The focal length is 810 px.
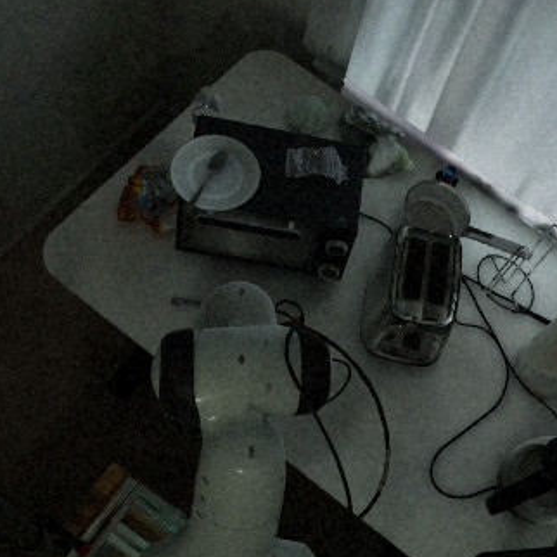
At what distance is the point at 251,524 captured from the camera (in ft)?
3.152

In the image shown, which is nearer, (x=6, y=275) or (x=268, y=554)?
(x=268, y=554)

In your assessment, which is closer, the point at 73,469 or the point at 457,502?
the point at 457,502

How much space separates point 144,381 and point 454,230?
3.451ft

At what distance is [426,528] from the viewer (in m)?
1.559

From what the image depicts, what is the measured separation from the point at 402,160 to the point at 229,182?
18.39 inches

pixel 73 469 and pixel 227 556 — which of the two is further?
pixel 73 469

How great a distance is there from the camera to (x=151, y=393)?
2.375 m

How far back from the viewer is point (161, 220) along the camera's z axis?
1729 mm

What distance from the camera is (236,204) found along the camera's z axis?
1.555 meters

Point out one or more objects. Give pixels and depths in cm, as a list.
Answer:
- silver toaster (421,294): 156.2 cm
- white plate (243,187): 158.3 cm
- black toaster oven (249,232): 156.8 cm
- glass electric kettle (535,495): 140.3 cm

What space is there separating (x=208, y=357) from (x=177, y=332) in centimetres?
5.4

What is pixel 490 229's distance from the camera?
185.6cm

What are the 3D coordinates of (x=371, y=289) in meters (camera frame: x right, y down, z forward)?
(0.195, 0.023, 1.689)

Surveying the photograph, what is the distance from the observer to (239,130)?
1.647 meters

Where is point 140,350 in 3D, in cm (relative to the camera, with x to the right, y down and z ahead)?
(-40.2, 21.0, 239.6)

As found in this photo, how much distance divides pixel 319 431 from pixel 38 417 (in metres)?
1.029

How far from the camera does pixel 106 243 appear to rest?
5.702ft
